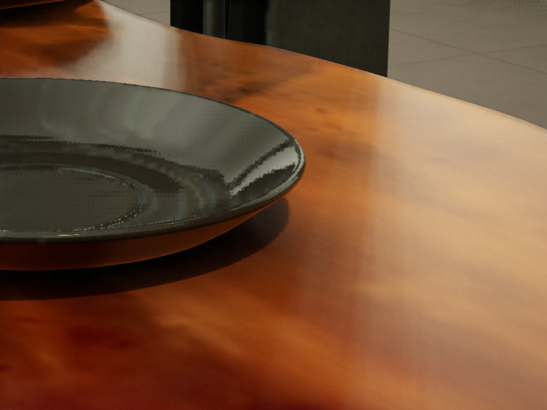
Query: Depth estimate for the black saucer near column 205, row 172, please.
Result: about 49.8 centimetres
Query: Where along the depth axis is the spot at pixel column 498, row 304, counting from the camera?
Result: about 41.4 centimetres
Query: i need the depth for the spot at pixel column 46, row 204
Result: about 47.0 centimetres
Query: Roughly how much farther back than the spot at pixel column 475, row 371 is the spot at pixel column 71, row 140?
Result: about 15.0 centimetres
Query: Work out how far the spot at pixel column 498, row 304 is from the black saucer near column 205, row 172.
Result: about 11.9 centimetres
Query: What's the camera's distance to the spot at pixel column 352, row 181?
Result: about 51.4 centimetres
